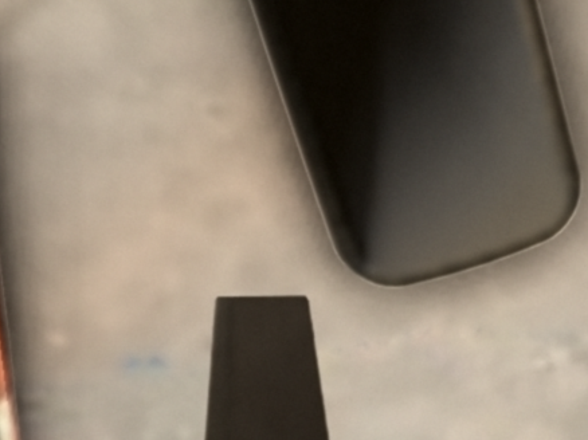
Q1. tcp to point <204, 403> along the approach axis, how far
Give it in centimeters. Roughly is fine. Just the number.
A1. 11

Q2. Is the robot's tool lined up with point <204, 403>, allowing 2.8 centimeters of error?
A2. No.

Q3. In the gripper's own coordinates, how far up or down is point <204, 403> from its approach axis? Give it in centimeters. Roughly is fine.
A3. 6 down

